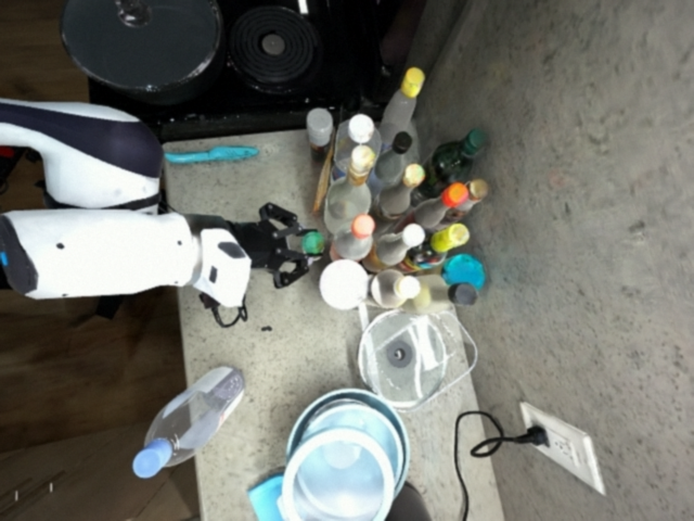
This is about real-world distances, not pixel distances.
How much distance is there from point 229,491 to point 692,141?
0.801 meters

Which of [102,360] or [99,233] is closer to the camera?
[99,233]

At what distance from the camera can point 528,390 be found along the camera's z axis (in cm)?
42.4

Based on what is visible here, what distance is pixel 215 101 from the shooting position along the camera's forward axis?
0.559m

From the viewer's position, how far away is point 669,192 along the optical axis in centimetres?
22.2

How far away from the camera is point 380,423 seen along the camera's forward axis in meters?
0.505

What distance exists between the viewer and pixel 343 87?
589 millimetres

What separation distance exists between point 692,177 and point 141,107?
813 mm

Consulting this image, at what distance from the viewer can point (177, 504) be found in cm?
60.2

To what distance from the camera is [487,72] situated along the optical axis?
0.392 metres

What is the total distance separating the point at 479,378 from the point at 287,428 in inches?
16.43

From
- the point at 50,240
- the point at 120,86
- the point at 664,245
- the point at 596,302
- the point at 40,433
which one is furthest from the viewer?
the point at 40,433

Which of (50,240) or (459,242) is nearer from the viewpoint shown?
(50,240)

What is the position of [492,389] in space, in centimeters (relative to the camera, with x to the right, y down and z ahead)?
(29.1, 25.6, 51.9)

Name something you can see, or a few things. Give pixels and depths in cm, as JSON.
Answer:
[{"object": "frying pan", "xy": [196, 90], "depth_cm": 51.1}, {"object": "clear plastic bottle", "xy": [220, 389], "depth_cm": 42.5}]

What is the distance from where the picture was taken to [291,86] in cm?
57.9

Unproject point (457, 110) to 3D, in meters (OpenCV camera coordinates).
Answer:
(0.201, -0.274, 0.476)

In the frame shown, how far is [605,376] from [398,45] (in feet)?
1.860
